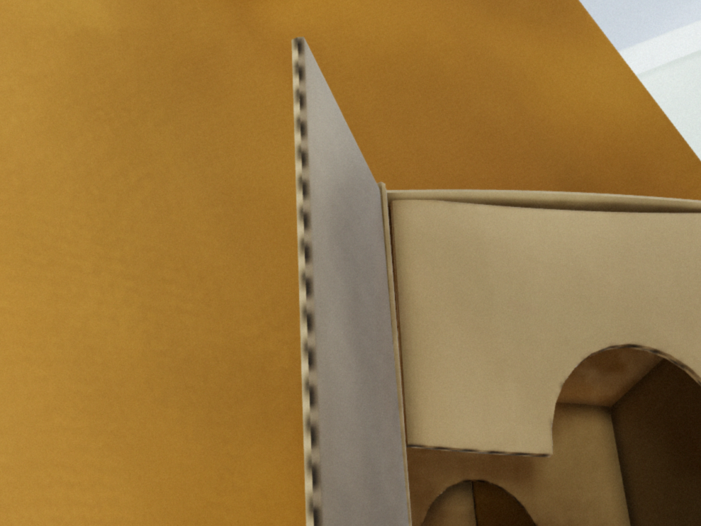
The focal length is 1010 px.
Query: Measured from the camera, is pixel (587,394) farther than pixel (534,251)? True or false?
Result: true
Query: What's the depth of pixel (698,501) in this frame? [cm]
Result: 30.0 cm
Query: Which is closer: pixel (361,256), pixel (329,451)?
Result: pixel (329,451)
